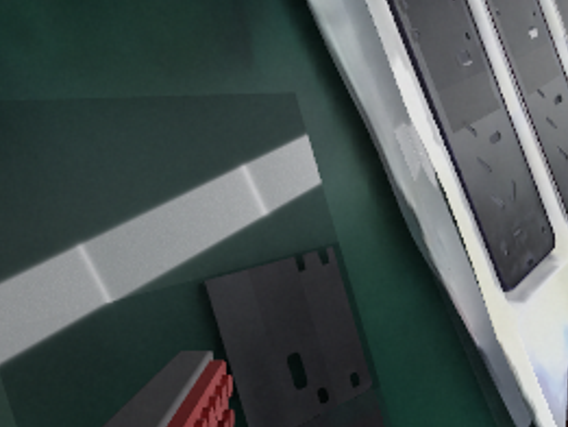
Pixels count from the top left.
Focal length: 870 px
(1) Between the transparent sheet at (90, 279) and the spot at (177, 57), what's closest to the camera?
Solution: The transparent sheet at (90, 279) is closest.
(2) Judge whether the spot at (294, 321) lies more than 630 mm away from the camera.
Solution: No.
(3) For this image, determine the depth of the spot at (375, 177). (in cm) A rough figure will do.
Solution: I'd estimate 39 cm.
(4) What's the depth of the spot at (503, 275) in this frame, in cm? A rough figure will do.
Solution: Its depth is about 41 cm.
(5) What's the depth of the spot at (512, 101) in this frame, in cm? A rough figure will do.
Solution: That's 47 cm.
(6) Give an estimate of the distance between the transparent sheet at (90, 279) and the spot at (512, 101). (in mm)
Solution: Around 280 mm.
